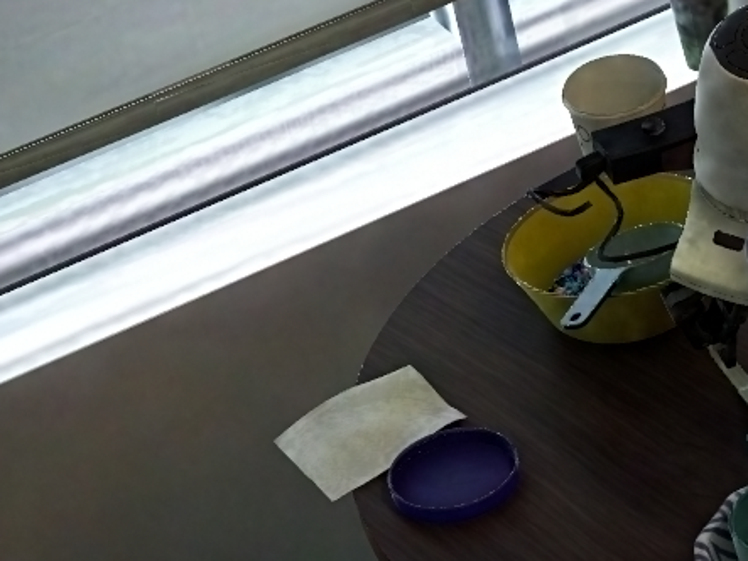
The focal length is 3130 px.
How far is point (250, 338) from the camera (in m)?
2.991
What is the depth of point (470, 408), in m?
2.367
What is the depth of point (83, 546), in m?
3.010
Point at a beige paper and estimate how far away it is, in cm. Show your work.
Pixel: (345, 438)
Opposite edges: (302, 470), (431, 387)
Span in pixels = √((431 − 302)² + (470 − 387)²) = 153 px
Real span ≈ 12.1 cm
Depth = focal length × real span ÷ span in pixels = 3130 × 12.1 ÷ 153 = 247.5 cm
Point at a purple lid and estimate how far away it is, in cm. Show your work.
Pixel: (441, 470)
Opposite edges: (390, 491), (518, 459)
Span in pixels = √((518 − 390)² + (491 − 459)²) = 132 px
Real span ≈ 9.8 cm
Depth = focal length × real span ÷ span in pixels = 3130 × 9.8 ÷ 132 = 232.4 cm
